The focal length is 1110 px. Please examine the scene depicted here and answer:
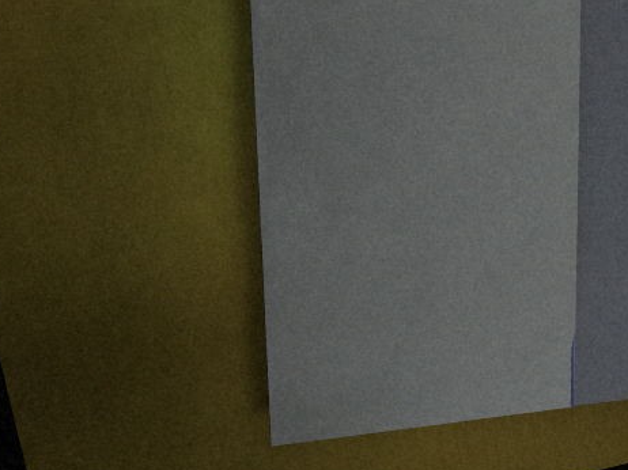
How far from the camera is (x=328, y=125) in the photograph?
0.553m

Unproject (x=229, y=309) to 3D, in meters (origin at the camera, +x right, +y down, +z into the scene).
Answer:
(-0.047, 0.041, 0.610)

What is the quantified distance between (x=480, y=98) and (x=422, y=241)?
0.079m

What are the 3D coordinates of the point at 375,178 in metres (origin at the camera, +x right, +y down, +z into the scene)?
(0.031, -0.029, 0.566)

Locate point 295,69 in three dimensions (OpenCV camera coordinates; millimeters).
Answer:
(-9, -81, 542)

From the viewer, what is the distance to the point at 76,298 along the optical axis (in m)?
0.590

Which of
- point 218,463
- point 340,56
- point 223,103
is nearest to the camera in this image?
point 340,56

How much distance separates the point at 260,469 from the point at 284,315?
0.115m

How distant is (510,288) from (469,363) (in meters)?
0.046

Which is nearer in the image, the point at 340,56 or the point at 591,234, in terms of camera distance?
the point at 340,56

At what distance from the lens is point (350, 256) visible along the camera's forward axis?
57.0 cm

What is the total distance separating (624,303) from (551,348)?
0.159 ft

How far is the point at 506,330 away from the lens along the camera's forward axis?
0.607 metres

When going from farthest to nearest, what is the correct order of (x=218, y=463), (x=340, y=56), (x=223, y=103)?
(x=218, y=463), (x=223, y=103), (x=340, y=56)

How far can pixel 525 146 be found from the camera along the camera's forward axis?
587 millimetres

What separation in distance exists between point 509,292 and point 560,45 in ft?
0.436

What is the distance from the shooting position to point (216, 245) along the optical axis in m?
0.601

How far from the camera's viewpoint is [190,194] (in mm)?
592

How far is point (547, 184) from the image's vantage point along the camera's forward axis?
1.954 ft

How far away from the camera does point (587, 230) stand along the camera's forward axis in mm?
610

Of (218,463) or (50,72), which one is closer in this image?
(50,72)
